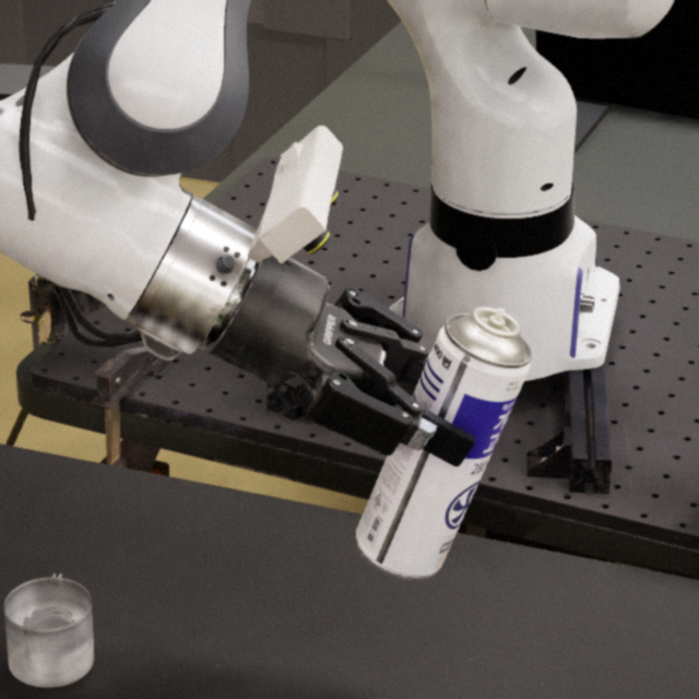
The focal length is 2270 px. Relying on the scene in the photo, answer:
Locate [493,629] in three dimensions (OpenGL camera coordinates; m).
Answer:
(0.101, -0.197, -1.593)

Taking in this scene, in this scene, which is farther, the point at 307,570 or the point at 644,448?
the point at 644,448

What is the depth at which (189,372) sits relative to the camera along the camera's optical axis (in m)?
1.86

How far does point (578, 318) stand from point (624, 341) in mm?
134

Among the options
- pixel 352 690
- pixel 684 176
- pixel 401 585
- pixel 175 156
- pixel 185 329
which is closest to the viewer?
pixel 175 156

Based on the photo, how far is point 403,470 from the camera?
141.9 centimetres

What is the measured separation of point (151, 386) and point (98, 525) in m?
0.17

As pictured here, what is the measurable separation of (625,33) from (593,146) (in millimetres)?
656

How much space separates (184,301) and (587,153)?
1003mm

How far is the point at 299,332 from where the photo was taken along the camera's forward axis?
1.37 m

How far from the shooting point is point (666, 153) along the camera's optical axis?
2287 mm

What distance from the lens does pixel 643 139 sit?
2.32 meters

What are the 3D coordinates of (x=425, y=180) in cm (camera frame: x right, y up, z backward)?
(7.4, 16.5, -221.8)

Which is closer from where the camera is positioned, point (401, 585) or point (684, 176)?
point (401, 585)

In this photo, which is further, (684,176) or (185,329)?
(684,176)

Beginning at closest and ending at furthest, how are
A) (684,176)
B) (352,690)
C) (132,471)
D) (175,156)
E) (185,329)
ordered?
(175,156) → (185,329) → (352,690) → (132,471) → (684,176)

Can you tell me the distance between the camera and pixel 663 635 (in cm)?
159.0

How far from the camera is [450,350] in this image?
1382mm

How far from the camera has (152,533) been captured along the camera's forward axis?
169.2 cm

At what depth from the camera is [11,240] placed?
1.35 metres

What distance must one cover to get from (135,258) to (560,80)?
508mm

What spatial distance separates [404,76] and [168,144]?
1.20 m

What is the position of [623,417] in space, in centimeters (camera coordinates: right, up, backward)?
(21.9, -5.5, -181.0)
